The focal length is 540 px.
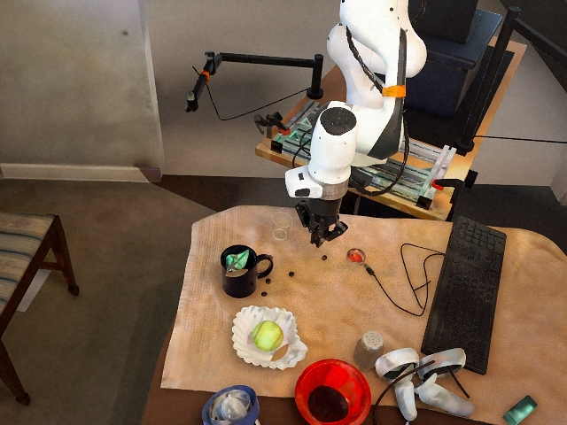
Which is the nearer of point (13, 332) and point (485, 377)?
point (485, 377)

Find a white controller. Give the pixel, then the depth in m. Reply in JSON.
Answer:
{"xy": [388, 362], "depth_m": 1.048}

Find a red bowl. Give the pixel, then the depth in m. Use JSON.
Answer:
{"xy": [312, 394], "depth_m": 1.066}

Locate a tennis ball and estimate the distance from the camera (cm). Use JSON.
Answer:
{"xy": [266, 336], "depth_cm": 109.3}

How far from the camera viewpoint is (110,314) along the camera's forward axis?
6.864 feet

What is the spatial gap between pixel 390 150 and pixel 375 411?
0.51m

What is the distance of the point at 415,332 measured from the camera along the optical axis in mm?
1184

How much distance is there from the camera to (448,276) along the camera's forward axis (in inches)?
50.29

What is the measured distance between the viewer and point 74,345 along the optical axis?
1989mm

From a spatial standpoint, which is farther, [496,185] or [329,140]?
[496,185]

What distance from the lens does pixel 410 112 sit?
1848 mm

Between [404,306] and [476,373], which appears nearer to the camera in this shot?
[476,373]

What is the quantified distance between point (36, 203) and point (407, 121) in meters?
1.73

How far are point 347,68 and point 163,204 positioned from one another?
1402mm

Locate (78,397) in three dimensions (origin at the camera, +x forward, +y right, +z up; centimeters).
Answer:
(184.8, -70.5, -63.8)

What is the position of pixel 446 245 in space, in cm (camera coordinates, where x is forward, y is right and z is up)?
(137.2, 41.7, -8.5)

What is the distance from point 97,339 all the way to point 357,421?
4.319ft

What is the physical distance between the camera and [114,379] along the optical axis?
1.90 metres

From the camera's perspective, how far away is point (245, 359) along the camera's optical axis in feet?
3.54

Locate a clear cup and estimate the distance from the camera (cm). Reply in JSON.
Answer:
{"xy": [281, 233], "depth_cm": 132.7}

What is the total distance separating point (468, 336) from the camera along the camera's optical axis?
3.836 ft
